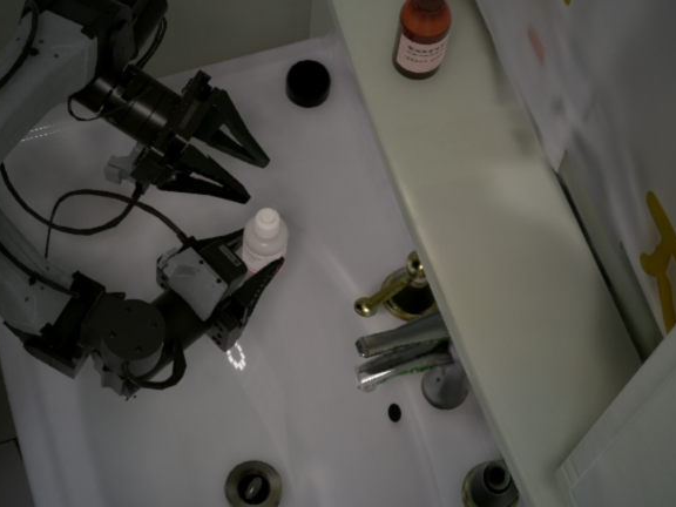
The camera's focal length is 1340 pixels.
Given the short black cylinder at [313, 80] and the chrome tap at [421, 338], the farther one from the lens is the short black cylinder.
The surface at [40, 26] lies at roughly 108.2cm from the camera.
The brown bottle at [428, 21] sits 106.5cm from the camera.
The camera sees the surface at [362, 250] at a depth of 144.2cm.
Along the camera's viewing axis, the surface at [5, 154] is 103.4cm out.
